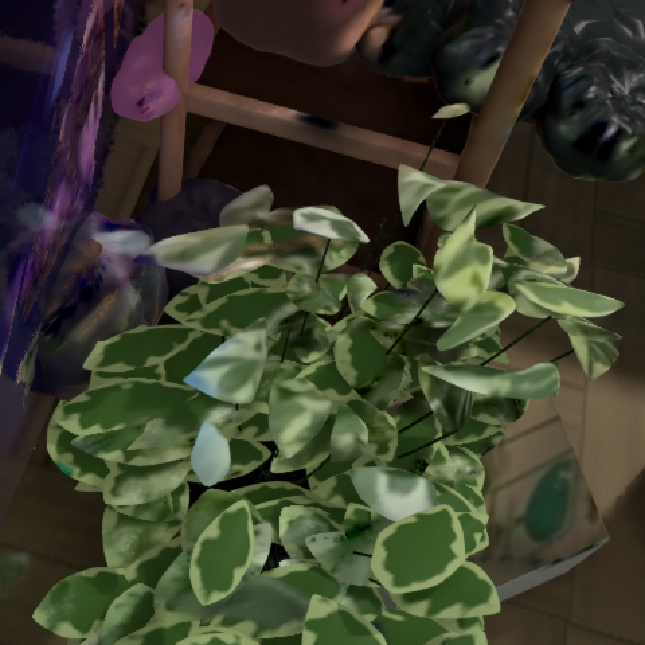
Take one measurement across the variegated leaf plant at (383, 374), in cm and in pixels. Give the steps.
True span ~ 28.4 cm
Endpoints: (91, 374), (602, 374)
Span in pixels = 602 - 91 = 511 px
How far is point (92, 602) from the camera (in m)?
0.471
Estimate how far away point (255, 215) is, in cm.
55.0
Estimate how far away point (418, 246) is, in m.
0.716
